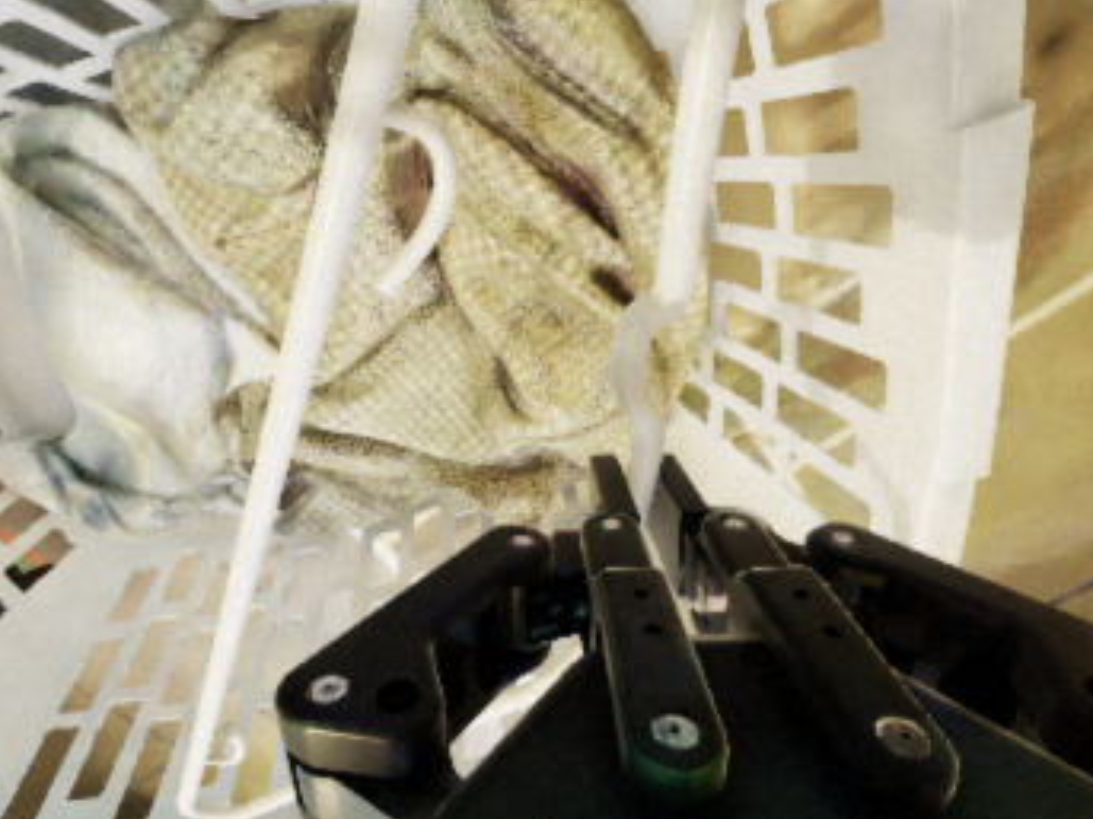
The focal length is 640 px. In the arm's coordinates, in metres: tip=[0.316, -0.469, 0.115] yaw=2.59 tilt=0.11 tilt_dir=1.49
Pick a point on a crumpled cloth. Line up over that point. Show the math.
Crumpled cloth: at (84, 278)
Going straight down, the gripper lands at: (549, 295)
Error right in the picture ≈ -0.252 m
Error up in the picture ≈ 0.013 m
Picture right, in the arm's axes = (cos(yaw), sin(yaw)) = (cos(2.59), sin(2.59)) = (-0.852, 0.524)
Picture up, in the arm's axes = (-sin(yaw), cos(yaw)) = (-0.524, -0.852)
Move = error right × picture right + error up × picture up = -0.252 × (-0.852, 0.524) + 0.013 × (-0.524, -0.852) = (0.208, -0.143) m
New position = tip + move = (0.316, -0.469) + (0.208, -0.143) = (0.524, -0.612) m
Length of the move = √(0.208² + (-0.143)²) = 0.252 m
Lined up to begin with (within 0.02 m)? 0.252 ≥ 0.02, so no
